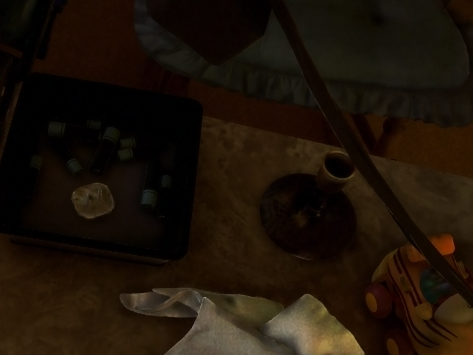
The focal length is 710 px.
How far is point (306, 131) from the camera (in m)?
1.46
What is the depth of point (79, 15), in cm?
155.1
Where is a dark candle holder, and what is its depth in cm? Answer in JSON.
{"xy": [311, 204], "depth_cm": 65.3}
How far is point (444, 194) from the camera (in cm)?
71.4
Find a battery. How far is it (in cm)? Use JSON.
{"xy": [101, 162], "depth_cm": 66.4}
